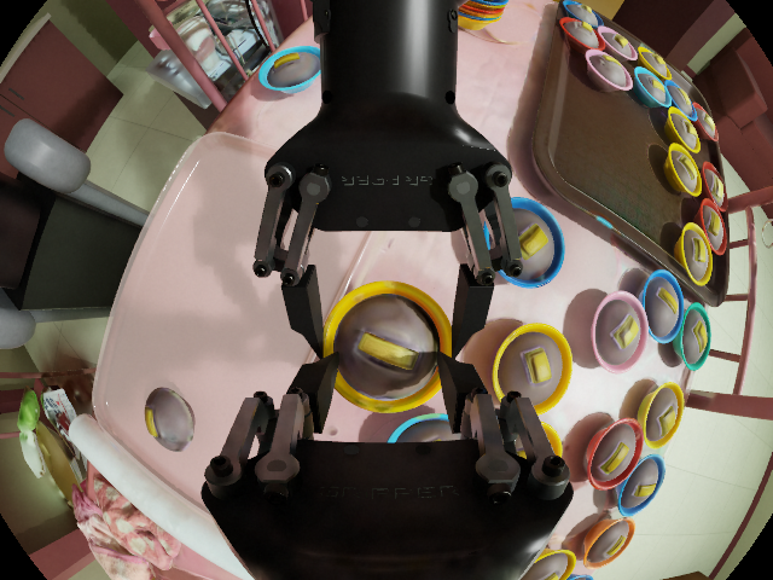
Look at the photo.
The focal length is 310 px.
(1) How far does the arm still need to advance before the fingertips are even with the red container at pixel x=615, y=450? Use a full sentence.
Solution: Along the tool axis, the red container at pixel x=615, y=450 sits beyond the tool tip by 0.8 cm.
(2) does the point at x=666, y=193 fall within 78 cm of gripper tips
(Y/N)
Solution: Y
(3) Report the horizontal and vertical correction that brings the gripper in line with the red container at pixel x=615, y=450. Use a full sentence.
Solution: Pointing the fingers straight at the red container at pixel x=615, y=450 calls for a shift of 21.3 cm right and 11.5 cm down.
